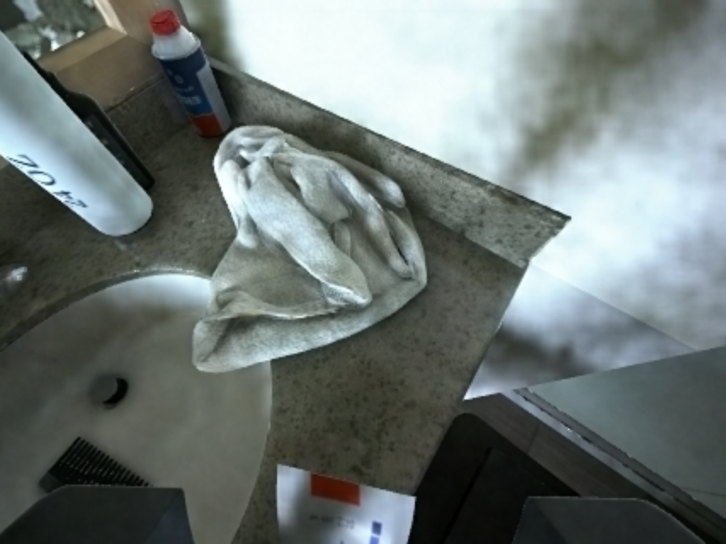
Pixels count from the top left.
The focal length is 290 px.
is the camera less than 50cm away from the spot at pixel (611, 29)
yes

Calculate the distance from the black comb at (53, 480) to the can at (209, 118).
roughly 53.7cm

Estimate how far from the lens the white towel at (306, 215) is.
Looks like 30.1cm.

Out of the spot at pixel (721, 84) and the black comb at (53, 480), which one is the farther away?
The black comb at (53, 480) sits farther back.

